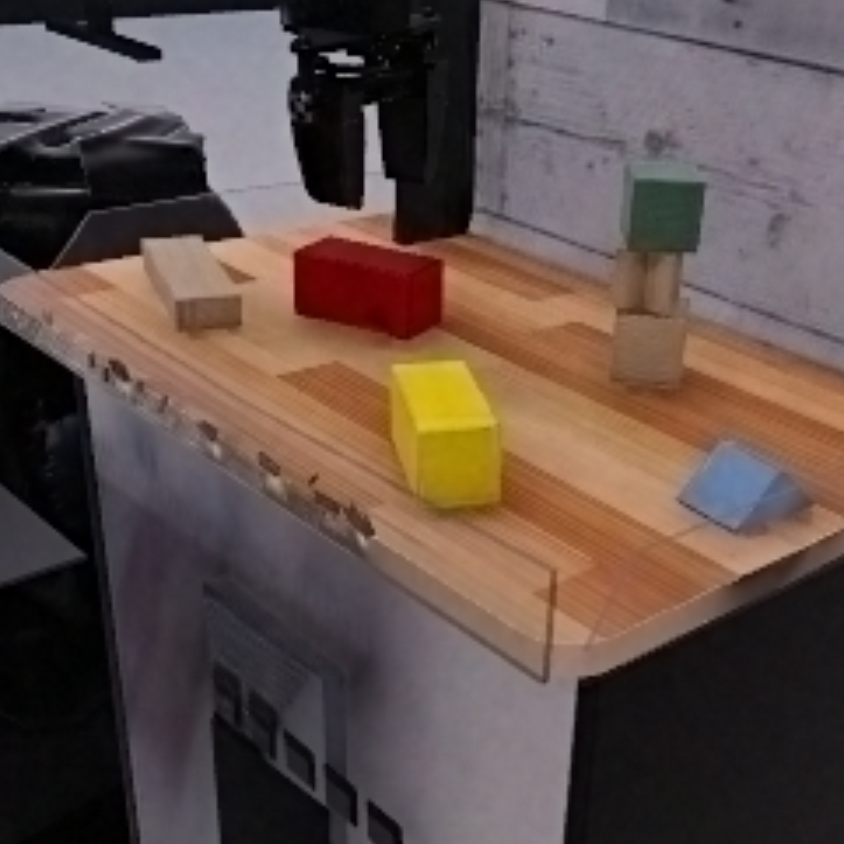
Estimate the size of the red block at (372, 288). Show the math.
Actual size ≈ 6.7 cm
Opposite edges: (294, 272), (444, 304)
Apparent size = sqrt((444 - 294)^2 + (304 - 272)^2) = 153 px
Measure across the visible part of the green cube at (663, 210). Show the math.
Actual size ≈ 3.6 cm
Opposite edges: (663, 161), (663, 252)
Apparent size = 252 - 161 = 91 px
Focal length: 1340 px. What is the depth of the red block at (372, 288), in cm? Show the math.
Distance from the camera = focal length * actual size / apparent size = 1340 * 6.7 / 153 = 58.7 cm
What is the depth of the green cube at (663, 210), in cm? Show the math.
Distance from the camera = focal length * actual size / apparent size = 1340 * 3.6 / 91 = 53.0 cm
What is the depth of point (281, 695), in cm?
52.7
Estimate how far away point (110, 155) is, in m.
0.767
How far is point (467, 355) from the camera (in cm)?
57.2
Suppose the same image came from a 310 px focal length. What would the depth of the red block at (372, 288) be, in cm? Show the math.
Distance from the camera = focal length * actual size / apparent size = 310 * 6.7 / 153 = 13.6 cm
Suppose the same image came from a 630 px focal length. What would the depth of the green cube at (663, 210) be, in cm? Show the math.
Distance from the camera = focal length * actual size / apparent size = 630 * 3.6 / 91 = 24.9 cm
